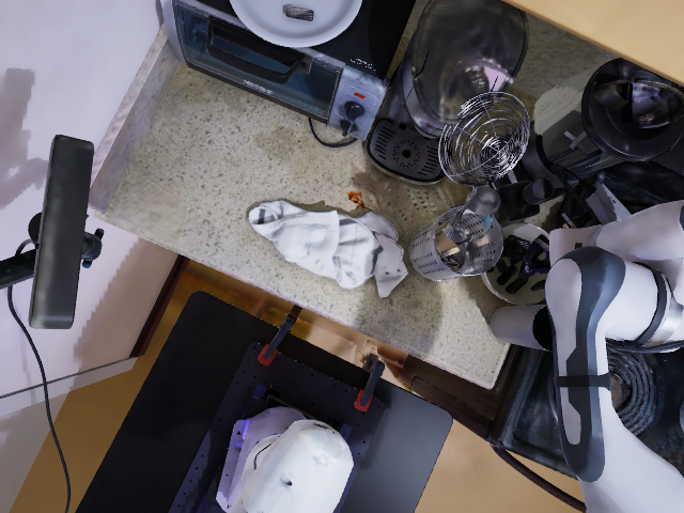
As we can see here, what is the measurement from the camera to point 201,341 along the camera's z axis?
1.012 metres

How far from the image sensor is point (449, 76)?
715 millimetres

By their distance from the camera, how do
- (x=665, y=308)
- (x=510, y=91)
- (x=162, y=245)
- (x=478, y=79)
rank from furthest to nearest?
1. (x=510, y=91)
2. (x=162, y=245)
3. (x=478, y=79)
4. (x=665, y=308)

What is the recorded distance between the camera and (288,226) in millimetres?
954

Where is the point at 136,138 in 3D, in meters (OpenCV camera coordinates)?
(-0.389, -0.223, 0.952)

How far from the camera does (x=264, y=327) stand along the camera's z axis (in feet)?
3.370

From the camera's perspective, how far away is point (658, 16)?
15.59 inches

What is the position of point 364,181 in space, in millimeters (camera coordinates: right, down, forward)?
(46, -152, 1017)

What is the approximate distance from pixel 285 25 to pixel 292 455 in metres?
0.645

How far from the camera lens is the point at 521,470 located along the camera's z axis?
99.2cm

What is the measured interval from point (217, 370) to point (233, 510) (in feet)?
1.361

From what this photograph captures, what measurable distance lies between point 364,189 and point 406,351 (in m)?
0.332

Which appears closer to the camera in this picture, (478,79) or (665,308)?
(665,308)

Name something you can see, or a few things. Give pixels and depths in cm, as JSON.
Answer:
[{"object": "white cloth", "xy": [306, 234], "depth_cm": 94.3}, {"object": "coffee maker drip plate", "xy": [419, 142], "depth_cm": 101.6}, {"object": "silver round strainer", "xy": [525, 118], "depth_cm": 73.8}]

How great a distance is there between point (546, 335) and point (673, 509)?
432mm

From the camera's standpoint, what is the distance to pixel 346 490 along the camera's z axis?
3.291 ft

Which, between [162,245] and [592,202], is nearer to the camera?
[592,202]

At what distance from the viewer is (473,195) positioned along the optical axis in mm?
808
